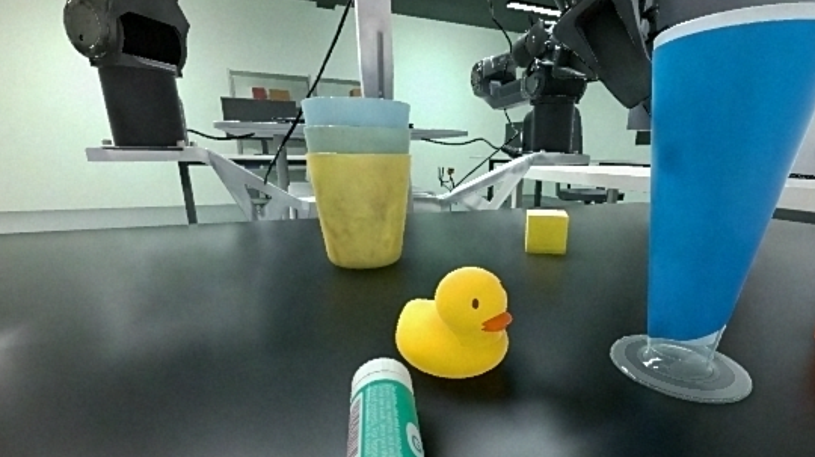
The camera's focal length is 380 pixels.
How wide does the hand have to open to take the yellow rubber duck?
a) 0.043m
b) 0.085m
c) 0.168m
a
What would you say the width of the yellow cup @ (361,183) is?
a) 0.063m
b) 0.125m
a
